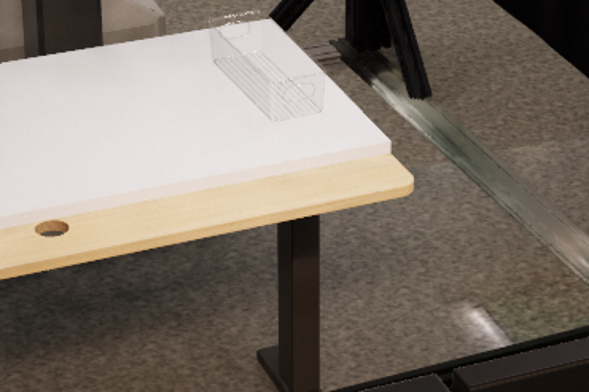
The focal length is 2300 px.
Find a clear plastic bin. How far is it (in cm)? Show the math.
Pixel: (282, 74)
Opposite edges: (240, 89), (291, 38)
Apparent size = √((291 − 240)² + (89 − 38)²) = 72 px
True size ≈ 11.9 cm
Depth = focal length × true size ÷ apparent size = 2300 × 11.9 ÷ 72 = 380.1 cm
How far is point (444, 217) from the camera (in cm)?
450.0
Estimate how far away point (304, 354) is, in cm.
386.9
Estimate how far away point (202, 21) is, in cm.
528.3
